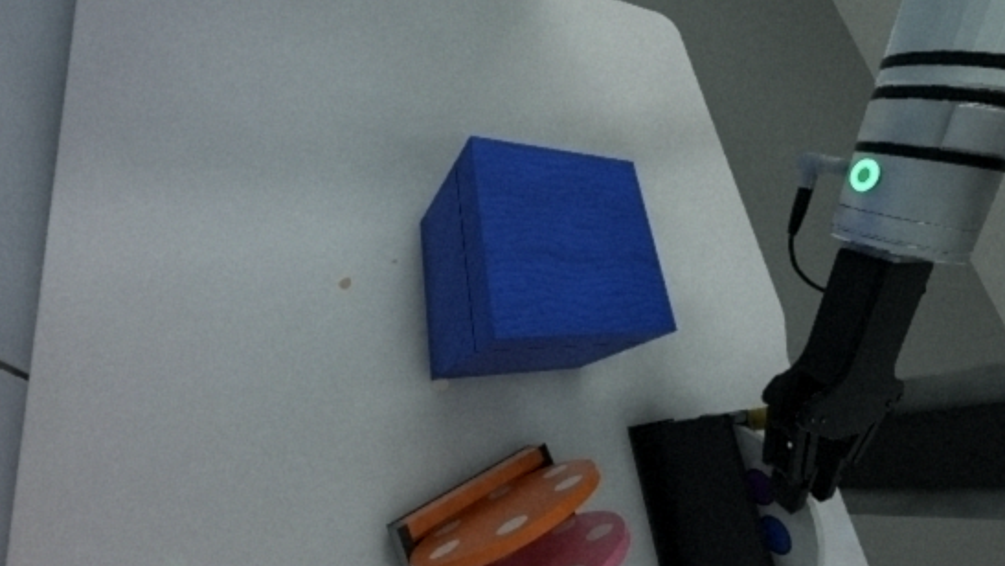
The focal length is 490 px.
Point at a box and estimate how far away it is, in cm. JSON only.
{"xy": [511, 252], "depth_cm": 25.5}
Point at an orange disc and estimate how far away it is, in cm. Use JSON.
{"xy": [550, 502], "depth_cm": 22.6}
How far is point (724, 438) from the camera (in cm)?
31.2
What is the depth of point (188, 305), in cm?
27.9
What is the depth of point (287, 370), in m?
0.289
